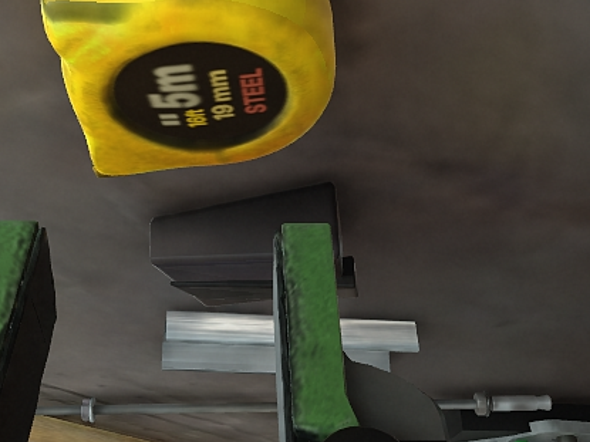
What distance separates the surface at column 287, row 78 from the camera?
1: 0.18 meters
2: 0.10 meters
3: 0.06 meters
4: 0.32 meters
1
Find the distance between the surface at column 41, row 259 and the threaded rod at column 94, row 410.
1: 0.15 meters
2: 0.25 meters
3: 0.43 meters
3
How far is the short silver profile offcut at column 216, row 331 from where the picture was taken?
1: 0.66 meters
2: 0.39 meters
2
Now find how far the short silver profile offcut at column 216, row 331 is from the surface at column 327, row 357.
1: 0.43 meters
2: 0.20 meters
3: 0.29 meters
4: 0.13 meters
3
